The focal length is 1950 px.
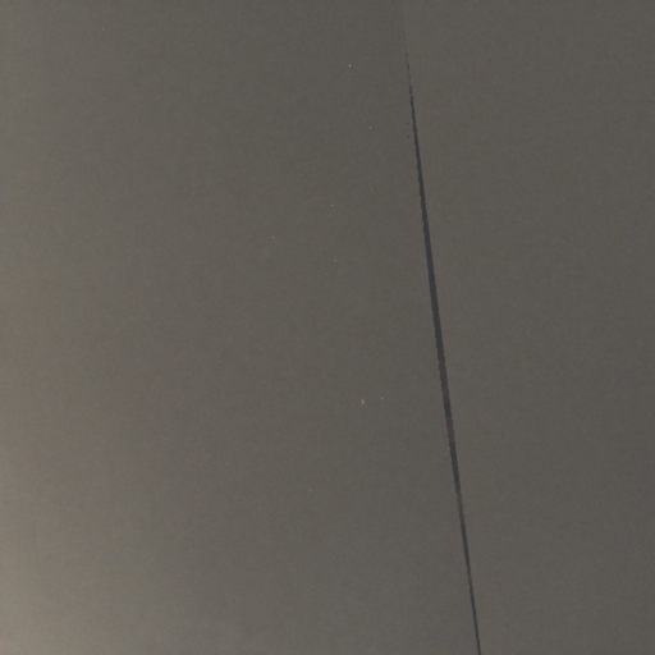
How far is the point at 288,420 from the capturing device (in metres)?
2.035

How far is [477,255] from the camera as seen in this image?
69.87 inches

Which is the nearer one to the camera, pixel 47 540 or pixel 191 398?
pixel 191 398

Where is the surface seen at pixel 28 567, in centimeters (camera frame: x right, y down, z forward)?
(-37.8, 30.4, 246.7)

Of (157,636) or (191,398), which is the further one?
(157,636)

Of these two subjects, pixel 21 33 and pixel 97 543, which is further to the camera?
pixel 97 543

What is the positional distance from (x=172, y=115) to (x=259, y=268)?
177 mm

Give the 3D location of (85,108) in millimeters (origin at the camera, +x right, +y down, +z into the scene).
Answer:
(-255, -230, 2045)

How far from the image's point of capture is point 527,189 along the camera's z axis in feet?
5.602

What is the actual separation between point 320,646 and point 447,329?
489 mm

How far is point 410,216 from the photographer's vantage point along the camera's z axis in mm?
1809

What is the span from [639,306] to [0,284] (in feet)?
2.859

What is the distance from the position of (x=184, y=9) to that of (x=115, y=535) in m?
0.707

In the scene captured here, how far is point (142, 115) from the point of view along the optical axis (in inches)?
78.46

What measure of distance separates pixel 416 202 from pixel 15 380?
2.340 feet

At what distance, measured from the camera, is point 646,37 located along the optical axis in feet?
5.142

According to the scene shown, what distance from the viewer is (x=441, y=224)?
178.8 centimetres

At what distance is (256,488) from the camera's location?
2.114 meters

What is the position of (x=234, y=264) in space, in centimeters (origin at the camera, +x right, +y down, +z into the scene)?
(-9.5, -6.5, 199.1)

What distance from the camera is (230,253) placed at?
1989 millimetres

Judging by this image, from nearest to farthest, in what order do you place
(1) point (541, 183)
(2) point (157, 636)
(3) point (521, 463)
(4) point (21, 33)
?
(1) point (541, 183) < (3) point (521, 463) < (4) point (21, 33) < (2) point (157, 636)

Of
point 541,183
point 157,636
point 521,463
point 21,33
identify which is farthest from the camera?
point 157,636

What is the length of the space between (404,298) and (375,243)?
0.195ft
